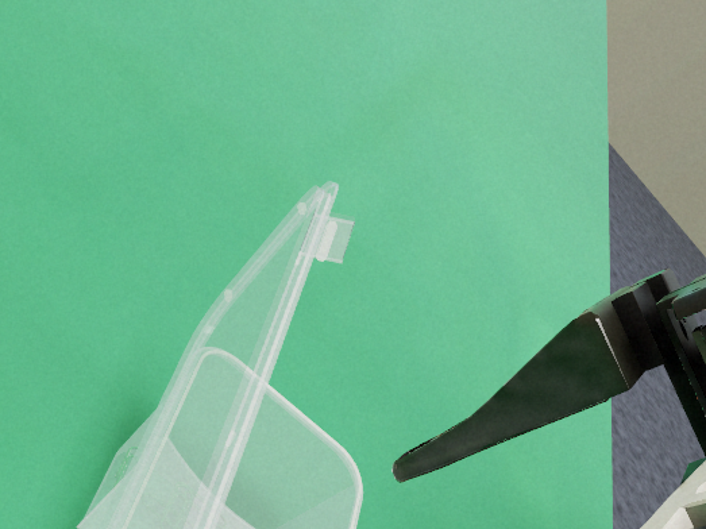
The surface at (506,436) sits deeper in the scene than the surface at (698,497), by 70 millimetres.
Along the camera's viewing axis, the surface at (705,386) is 265 millimetres out.
In this image, the depth of the surface at (463,423) is roughly 277 millimetres.
The surface at (621,375) has a depth from the camera of 248 millimetres.
The segment joining the surface at (621,375) and the surface at (506,436) has a length of 35 millimetres.
